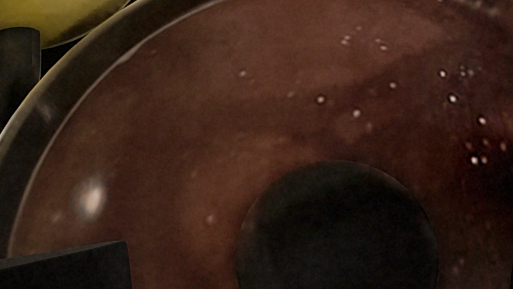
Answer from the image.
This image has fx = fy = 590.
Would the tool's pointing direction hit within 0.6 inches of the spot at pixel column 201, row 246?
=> No.
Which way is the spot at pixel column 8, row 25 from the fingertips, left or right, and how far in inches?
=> 4.4 inches to the left.
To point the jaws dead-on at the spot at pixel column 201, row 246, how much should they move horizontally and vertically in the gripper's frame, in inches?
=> 1.2 inches to the left and 0.5 inches down.
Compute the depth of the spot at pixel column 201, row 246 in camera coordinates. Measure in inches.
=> 6.2 inches.
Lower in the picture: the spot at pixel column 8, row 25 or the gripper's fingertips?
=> The gripper's fingertips.
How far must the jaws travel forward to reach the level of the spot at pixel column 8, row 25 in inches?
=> 4.5 inches.
